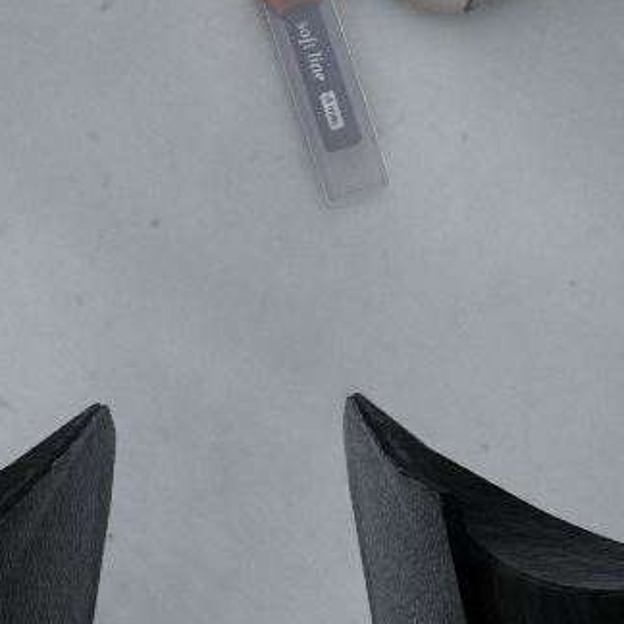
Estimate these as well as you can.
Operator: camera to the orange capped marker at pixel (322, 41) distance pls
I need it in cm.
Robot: 25.6 centimeters
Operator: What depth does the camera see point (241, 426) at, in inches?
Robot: 10.0 inches
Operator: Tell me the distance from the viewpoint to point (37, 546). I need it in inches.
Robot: 3.8 inches
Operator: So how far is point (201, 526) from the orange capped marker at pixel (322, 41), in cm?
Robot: 17.7 centimeters
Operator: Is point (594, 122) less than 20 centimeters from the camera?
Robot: No
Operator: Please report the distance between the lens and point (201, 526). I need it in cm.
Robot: 24.7 centimeters
